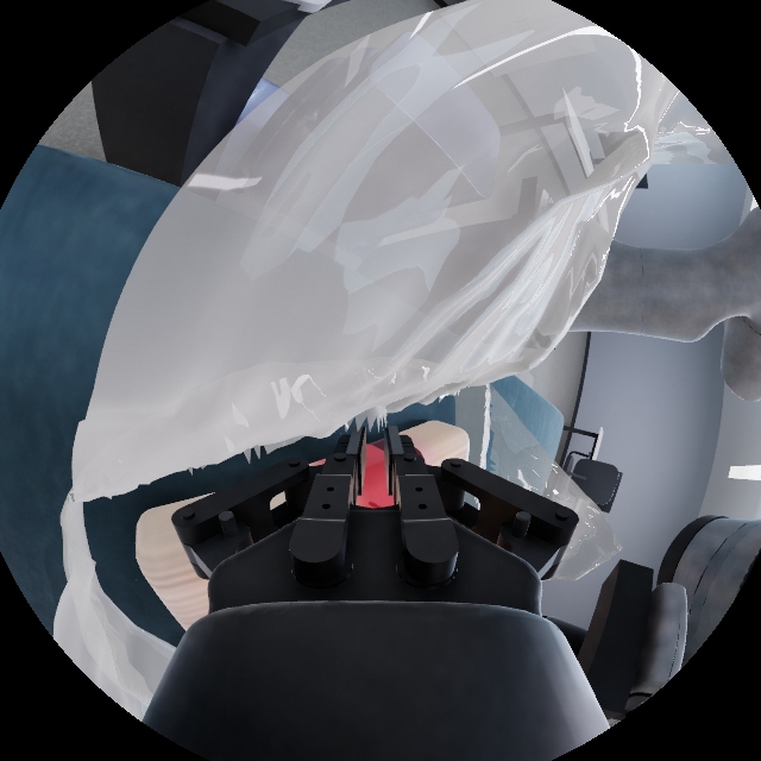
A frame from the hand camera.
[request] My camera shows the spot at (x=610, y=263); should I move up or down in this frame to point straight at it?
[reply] up
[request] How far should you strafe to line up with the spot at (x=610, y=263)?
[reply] right by 10.2 inches
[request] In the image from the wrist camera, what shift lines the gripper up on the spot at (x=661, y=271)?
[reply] right by 11.8 inches and up by 5.6 inches
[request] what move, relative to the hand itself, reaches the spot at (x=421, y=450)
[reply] right by 1.1 inches, down by 0.5 inches and forward by 0.9 inches
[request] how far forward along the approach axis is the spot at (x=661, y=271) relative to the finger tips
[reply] 2.2 inches
